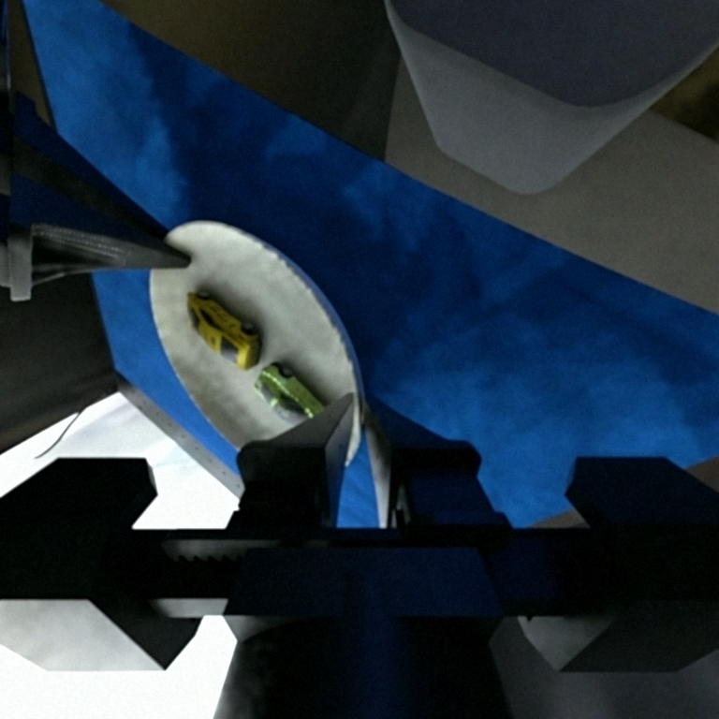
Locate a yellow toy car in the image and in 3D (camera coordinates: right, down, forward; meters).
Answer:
(234,341), at (-0.089, -0.013, 0.163)

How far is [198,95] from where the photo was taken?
0.13 meters

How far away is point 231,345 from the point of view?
16.5 centimetres

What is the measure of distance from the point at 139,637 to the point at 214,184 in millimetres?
209

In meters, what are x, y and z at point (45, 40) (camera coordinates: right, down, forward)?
(-0.223, -0.227, 0.163)

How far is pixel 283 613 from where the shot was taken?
39 mm

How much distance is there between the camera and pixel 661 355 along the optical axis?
0.304 ft

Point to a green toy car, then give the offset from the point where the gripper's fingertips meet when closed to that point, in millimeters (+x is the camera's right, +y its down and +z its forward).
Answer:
(285, 400), offset (-53, 5, 17)

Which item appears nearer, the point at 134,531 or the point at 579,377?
the point at 134,531

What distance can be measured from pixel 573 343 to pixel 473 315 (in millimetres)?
43

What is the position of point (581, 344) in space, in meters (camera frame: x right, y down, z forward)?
(0.099, -0.006, 0.102)

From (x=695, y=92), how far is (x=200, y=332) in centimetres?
90.3

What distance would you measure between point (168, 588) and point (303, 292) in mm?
129

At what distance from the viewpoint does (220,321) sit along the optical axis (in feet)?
0.55

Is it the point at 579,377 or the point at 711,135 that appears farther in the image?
the point at 711,135

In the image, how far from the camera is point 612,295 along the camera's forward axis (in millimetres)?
92

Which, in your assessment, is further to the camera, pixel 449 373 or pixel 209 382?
pixel 209 382

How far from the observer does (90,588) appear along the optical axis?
0.05 m

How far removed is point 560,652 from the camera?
6.3 centimetres
